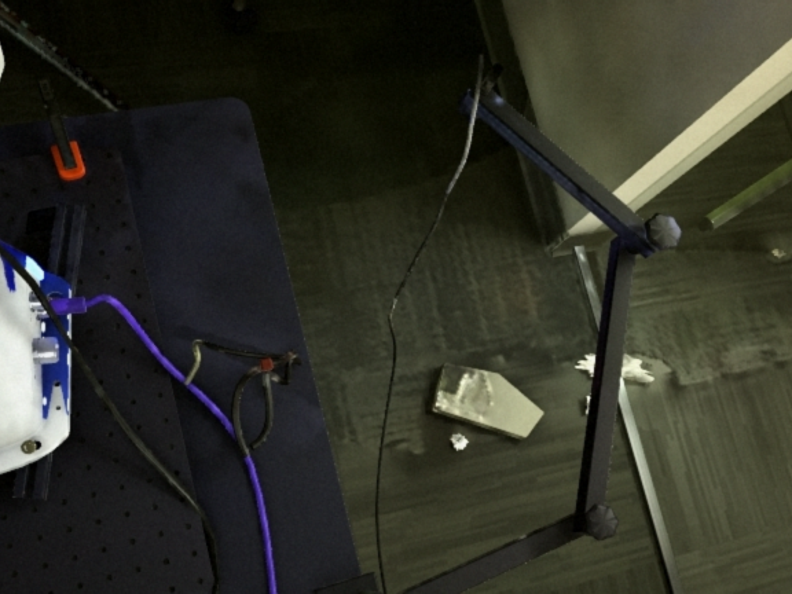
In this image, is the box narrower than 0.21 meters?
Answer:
Yes
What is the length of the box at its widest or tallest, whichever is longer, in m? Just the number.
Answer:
0.22
